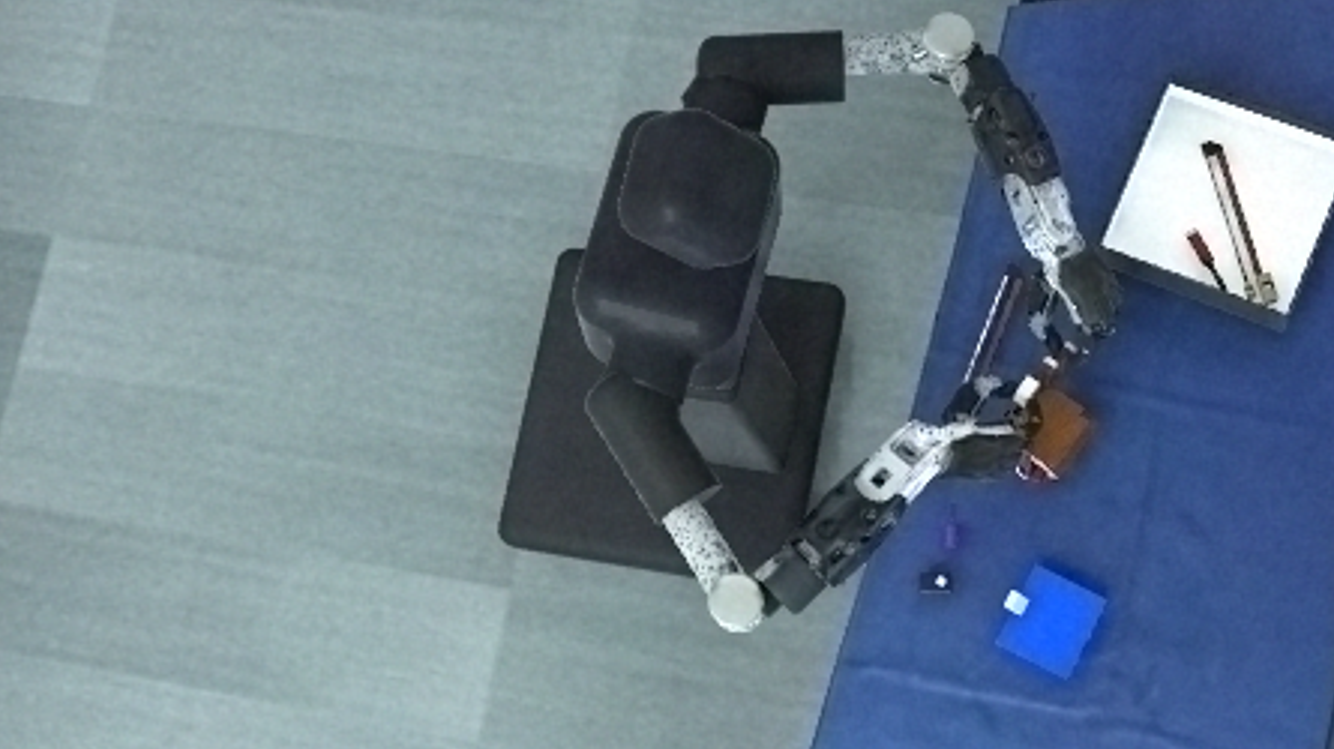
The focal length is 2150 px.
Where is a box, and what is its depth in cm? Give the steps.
Location: (1287, 211)
Endpoints: (1130, 164), (1321, 236)
Span in pixels = √((1321 − 1130)² + (236 − 164)²) = 204 px
Actual span ≈ 26.3 cm
Distance = focal length × actual span ÷ span in pixels = 2150 × 26.3 ÷ 204 = 277.2 cm
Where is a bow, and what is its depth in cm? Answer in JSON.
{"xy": [1224, 166], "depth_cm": 282.2}
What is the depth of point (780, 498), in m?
3.44
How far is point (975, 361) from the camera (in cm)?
283.2
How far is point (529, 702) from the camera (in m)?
3.56
